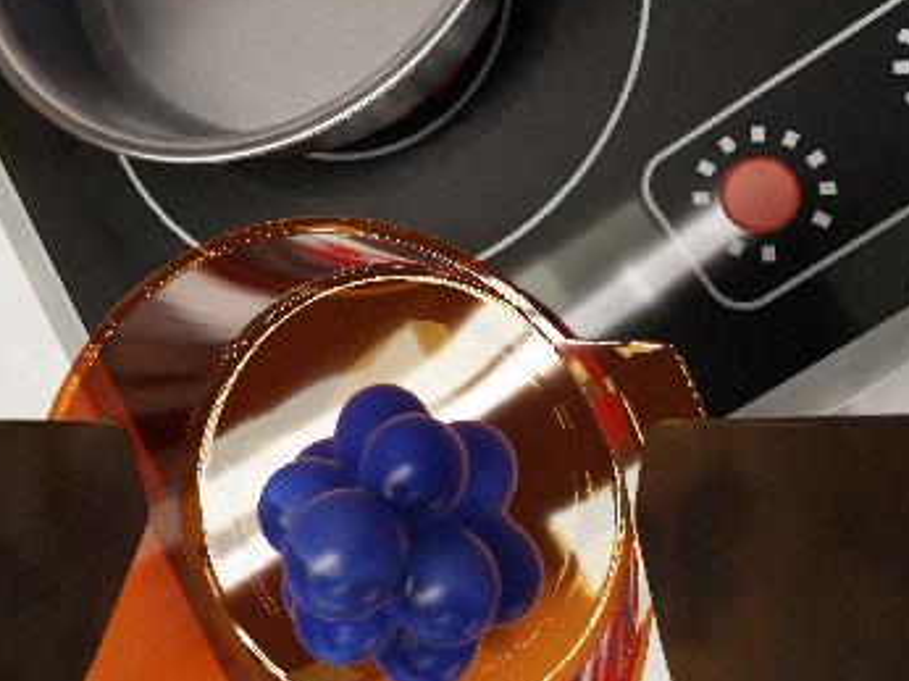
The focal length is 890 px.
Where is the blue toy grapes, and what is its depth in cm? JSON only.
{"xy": [424, 503], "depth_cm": 12.5}
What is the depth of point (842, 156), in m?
0.140
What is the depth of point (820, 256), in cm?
13.9
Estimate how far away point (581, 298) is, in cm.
14.7
